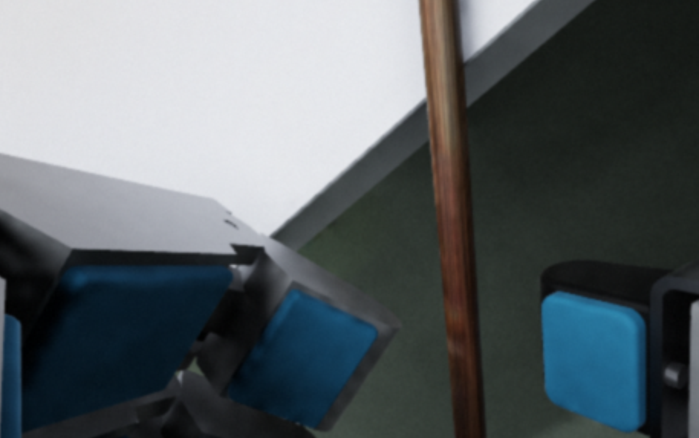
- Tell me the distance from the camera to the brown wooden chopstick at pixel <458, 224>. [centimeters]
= 10.8
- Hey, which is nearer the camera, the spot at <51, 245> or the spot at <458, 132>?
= spot at <51, 245>
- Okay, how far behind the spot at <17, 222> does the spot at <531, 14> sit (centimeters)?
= 4.3
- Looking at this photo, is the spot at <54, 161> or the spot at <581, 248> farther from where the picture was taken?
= spot at <581, 248>
